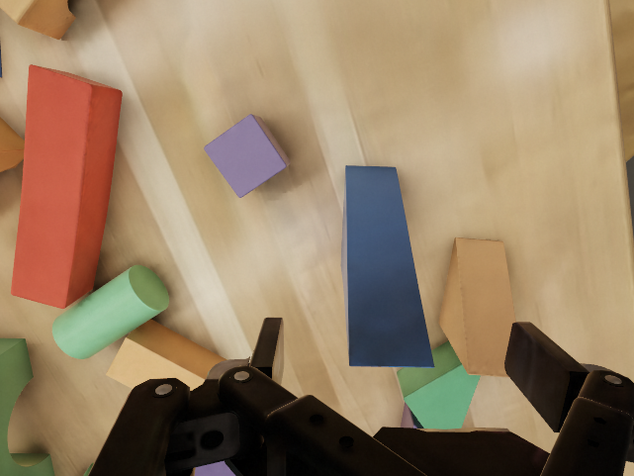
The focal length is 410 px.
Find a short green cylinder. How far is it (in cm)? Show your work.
Pixel: (88, 337)
Opposite edges: (95, 291), (124, 335)
Span in pixels = sqrt((124 - 95)**2 + (335 - 291)**2) = 53 px
Actual span ~ 3.8 cm
Distance from the camera = focal length * actual span / span in pixels = 410 * 3.8 / 53 = 29.4 cm
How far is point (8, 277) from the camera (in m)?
0.316
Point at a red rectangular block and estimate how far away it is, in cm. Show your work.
Pixel: (70, 147)
Opposite edges: (48, 304), (76, 75)
Span in pixels = sqrt((76 - 48)**2 + (304 - 75)**2) = 231 px
Actual span ~ 15.0 cm
Distance from the camera = focal length * actual span / span in pixels = 410 * 15.0 / 231 = 26.6 cm
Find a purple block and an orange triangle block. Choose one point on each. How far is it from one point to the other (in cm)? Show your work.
Purple block: pixel (249, 158), depth ~ 25.6 cm
Orange triangle block: pixel (471, 285), depth ~ 29.3 cm
Offset across the image ~ 16.9 cm
Depth offset = 29.3 - 25.6 = 3.7 cm
Total distance = sqrt(offset across the image**2 + depth offset**2) = sqrt(16.9**2 + 3.7**2) = 17.3 cm
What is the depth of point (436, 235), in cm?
31.2
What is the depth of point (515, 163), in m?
0.296
